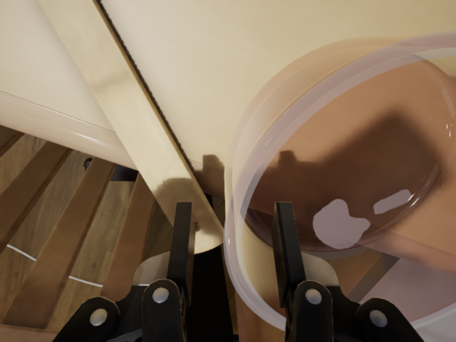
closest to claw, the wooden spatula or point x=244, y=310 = the wooden spatula
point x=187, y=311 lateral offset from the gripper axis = left by 3 inches
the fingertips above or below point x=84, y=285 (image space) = above
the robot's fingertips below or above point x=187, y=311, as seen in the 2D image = above
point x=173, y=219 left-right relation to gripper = left
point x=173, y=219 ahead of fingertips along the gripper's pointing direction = 1 inch
